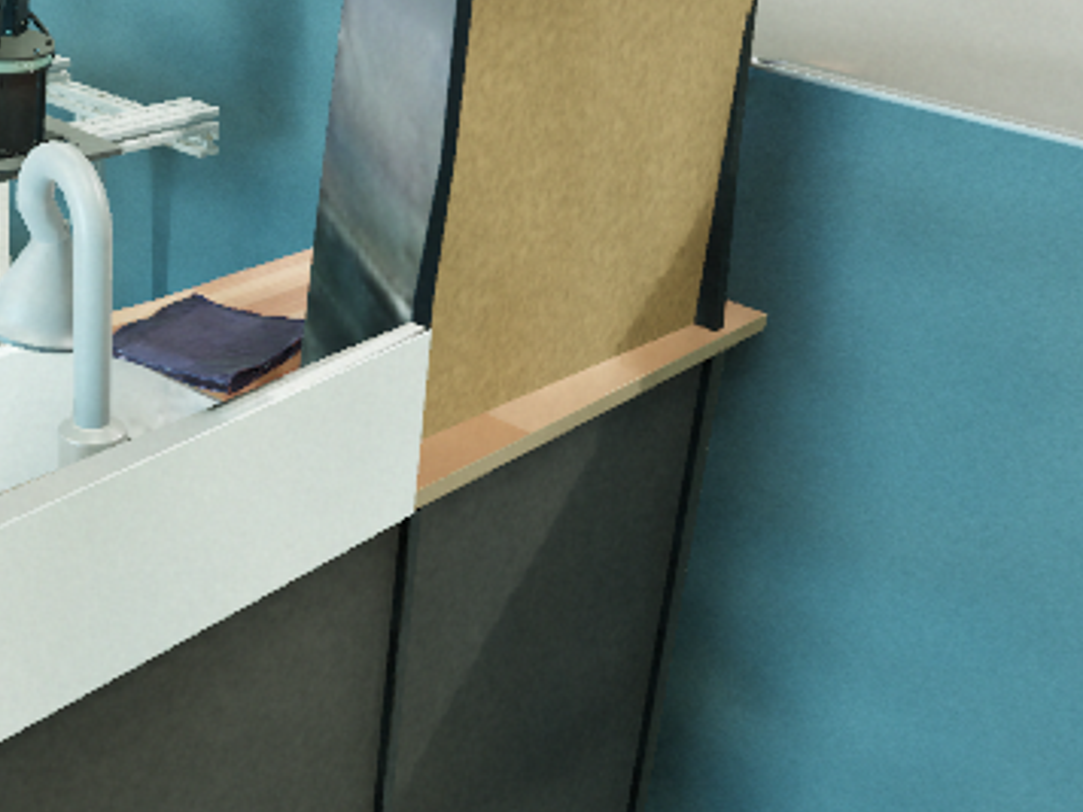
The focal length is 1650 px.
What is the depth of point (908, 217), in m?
1.087
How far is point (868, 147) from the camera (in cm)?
109.3
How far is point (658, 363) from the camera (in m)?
1.084
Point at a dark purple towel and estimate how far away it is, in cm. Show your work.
Location: (202, 336)
Opposite edges: (128, 322), (282, 362)
Apparent size = sqrt((282 - 128)^2 + (362 - 322)^2) = 159 px
Real size ≈ 10.8 cm
Distance = focal length * real size / apparent size = 1650 * 10.8 / 159 = 112.1 cm
